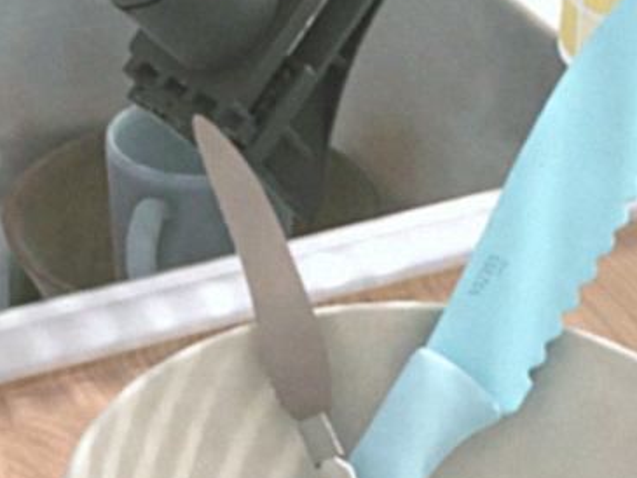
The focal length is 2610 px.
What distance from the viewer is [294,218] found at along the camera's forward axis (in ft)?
4.329

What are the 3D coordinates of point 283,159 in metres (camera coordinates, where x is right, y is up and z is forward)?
(-0.015, 0.035, 1.156)

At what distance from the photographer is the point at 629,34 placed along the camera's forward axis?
81.7 cm

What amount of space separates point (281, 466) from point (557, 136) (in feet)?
0.432

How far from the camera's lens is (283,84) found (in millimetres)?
1120

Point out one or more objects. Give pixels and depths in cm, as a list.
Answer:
- light blue utensil [595, 122]: 80.4 cm
- knife [301, 335]: 77.4 cm

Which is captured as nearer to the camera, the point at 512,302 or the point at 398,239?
the point at 512,302

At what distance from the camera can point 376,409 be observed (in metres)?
0.797

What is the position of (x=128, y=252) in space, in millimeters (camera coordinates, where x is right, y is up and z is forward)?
(-86, -6, 1185)

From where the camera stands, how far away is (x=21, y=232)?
1.256 m

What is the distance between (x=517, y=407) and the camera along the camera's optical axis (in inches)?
30.10

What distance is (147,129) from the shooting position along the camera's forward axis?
125.7 centimetres

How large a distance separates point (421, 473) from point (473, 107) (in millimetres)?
446

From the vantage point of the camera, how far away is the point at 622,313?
0.941 meters

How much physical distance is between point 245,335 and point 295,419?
31 mm

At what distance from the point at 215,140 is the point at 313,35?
33.3cm
